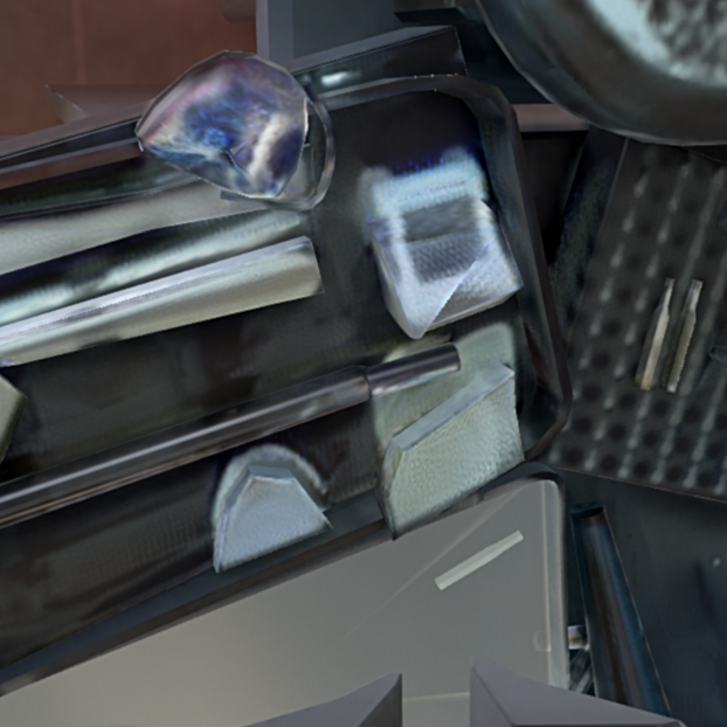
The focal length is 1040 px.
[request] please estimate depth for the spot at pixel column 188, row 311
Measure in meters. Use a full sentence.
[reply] The photo places the spot at pixel column 188, row 311 at a depth of 0.194 m.
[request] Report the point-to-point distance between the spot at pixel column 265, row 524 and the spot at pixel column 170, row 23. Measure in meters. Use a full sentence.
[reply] Measured in 3D, the distance from the spot at pixel column 265, row 524 to the spot at pixel column 170, row 23 is 0.815 m.
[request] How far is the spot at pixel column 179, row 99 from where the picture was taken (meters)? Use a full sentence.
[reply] The z-distance from the camera to the spot at pixel column 179, row 99 is 0.173 m.
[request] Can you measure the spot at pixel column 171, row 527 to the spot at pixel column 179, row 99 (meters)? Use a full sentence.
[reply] Taking depth into account, the spot at pixel column 171, row 527 and the spot at pixel column 179, row 99 are 0.086 m apart.
